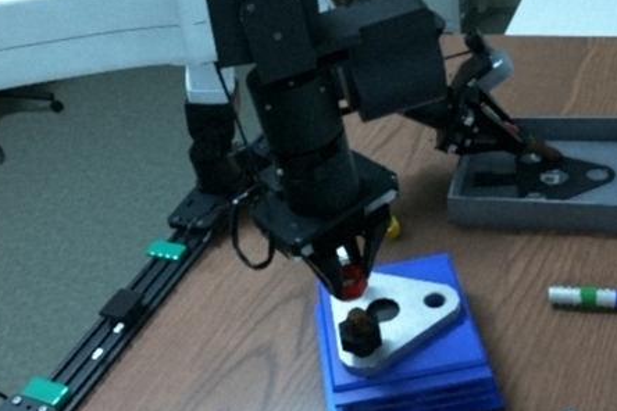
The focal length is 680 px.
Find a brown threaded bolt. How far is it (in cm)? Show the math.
Position in the image: (353, 315)
Opposite edges: (355, 307), (360, 337)
Span in the image = √((360 − 355)² + (337 − 307)²) = 30 px
Physical span ≈ 2.8 cm
Distance = focal length × physical span ÷ span in the image = 680 × 2.8 ÷ 30 = 63.5 cm
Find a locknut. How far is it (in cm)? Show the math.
Position in the image: (362, 283)
Opposite edges: (353, 301), (355, 266)
Span in the image = √((355 − 353)² + (301 − 266)²) = 35 px
Physical span ≈ 3.0 cm
Distance = focal length × physical span ÷ span in the image = 680 × 3.0 ÷ 35 = 58.3 cm
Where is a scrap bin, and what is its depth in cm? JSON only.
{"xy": [613, 218], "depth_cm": 78.4}
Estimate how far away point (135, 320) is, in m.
0.833
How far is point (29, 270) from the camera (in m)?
2.239
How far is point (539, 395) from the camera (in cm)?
65.6
